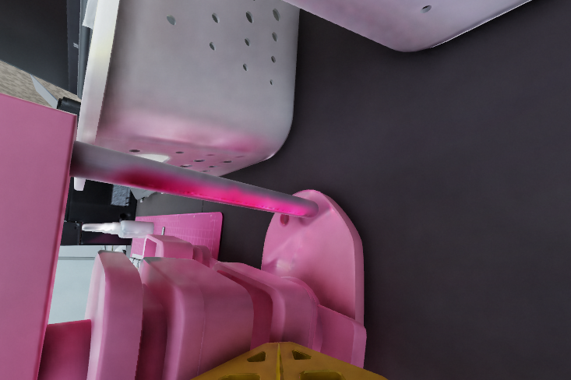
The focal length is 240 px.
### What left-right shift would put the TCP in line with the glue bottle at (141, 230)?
Roughly 23.9 cm to the left for the glue bottle at (141, 230).

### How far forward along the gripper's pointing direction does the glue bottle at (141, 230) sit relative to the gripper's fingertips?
That'd be 34.5 cm.

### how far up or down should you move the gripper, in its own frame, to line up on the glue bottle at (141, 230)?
For the arm to point straight at the glue bottle at (141, 230), its up/down shift in the gripper frame is 7.2 cm down.

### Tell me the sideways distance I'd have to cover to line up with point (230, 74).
It comes to 2.6 cm to the left.

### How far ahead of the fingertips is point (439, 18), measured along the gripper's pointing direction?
Estimated 3.8 cm.

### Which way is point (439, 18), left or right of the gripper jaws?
Right.

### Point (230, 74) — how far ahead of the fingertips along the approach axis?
That'd be 8.7 cm.

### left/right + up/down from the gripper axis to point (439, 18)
The in-plane displacement from the gripper axis to point (439, 18) amounts to 6.2 cm to the right and 12.1 cm up.

